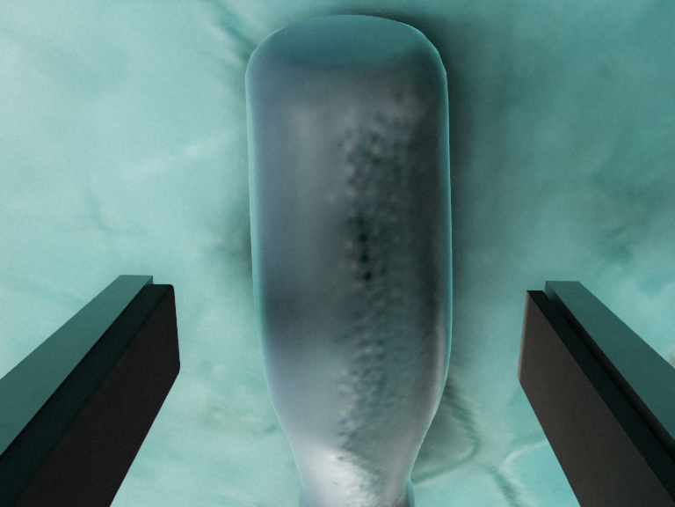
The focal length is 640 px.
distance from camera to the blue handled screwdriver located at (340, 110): 5.7 cm.
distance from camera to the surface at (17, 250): 8.9 cm.
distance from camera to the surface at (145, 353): 6.8 cm.
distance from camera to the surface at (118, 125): 8.0 cm.
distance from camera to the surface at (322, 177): 6.0 cm.
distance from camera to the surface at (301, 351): 7.3 cm.
